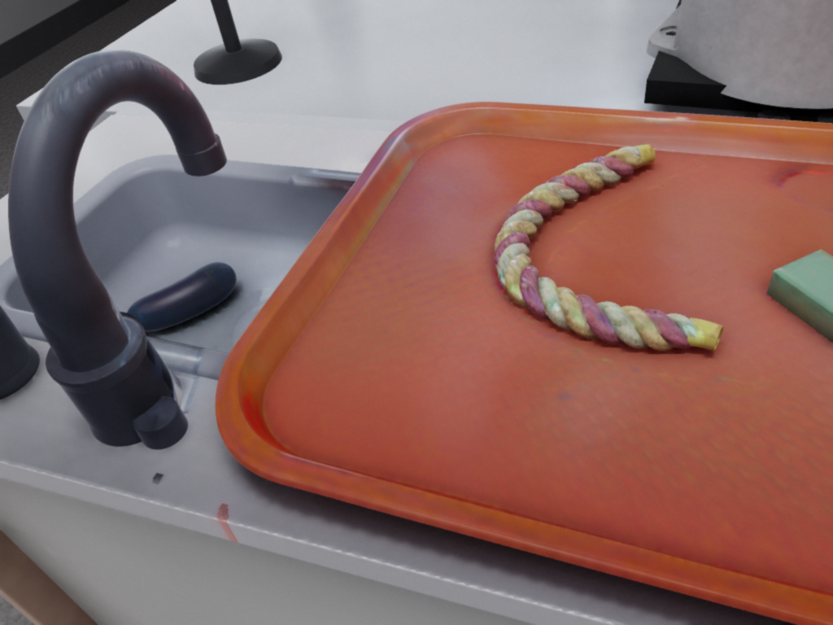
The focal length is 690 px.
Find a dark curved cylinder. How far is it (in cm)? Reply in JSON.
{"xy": [186, 303], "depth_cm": 43.5}
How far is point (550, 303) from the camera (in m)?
0.311
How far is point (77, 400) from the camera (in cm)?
28.8
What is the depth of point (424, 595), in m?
0.316
